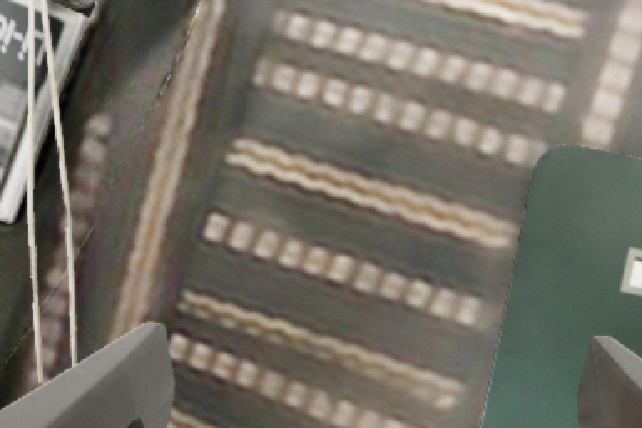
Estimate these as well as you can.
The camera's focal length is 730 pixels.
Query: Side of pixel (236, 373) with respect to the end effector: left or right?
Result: Left
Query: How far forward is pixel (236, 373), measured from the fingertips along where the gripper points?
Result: Approximately 5.9 cm
